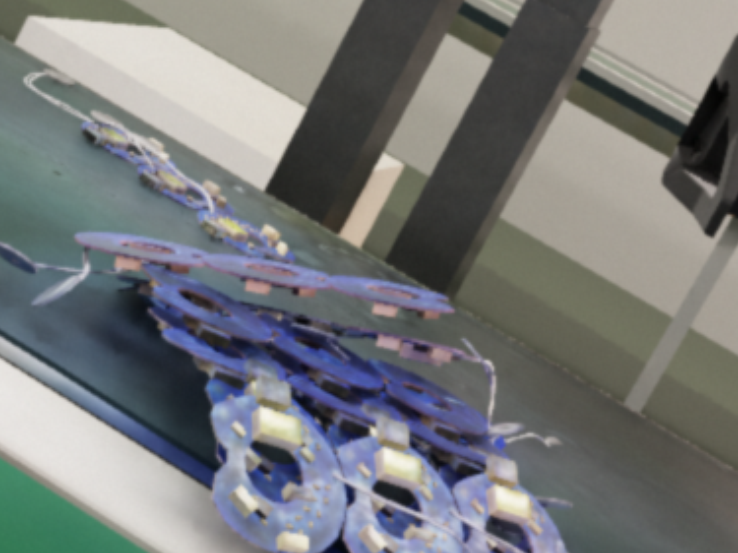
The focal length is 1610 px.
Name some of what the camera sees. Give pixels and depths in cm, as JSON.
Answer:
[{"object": "blue circuit board", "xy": [221, 227], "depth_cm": 71.5}]

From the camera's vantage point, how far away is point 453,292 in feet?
3.650

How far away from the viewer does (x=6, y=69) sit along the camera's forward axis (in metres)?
0.807

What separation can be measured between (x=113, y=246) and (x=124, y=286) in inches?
2.18

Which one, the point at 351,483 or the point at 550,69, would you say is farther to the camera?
the point at 550,69

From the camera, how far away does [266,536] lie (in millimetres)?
439

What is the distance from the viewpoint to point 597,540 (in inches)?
23.39

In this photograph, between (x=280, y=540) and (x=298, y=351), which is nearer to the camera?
(x=280, y=540)

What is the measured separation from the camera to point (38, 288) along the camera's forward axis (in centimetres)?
55.0

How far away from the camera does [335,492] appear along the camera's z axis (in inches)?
18.24

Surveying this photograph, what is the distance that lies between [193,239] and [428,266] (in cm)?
38.4

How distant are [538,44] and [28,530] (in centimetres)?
68.0

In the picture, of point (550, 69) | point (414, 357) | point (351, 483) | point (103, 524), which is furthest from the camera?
point (550, 69)

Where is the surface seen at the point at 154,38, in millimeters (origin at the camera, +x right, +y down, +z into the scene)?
(-306, -340, 2313)

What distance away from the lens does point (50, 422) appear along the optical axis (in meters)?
0.465

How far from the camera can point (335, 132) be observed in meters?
1.066

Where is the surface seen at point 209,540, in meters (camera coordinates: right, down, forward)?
(-0.043, 0.072, 0.445)

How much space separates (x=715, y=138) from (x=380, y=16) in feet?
1.733
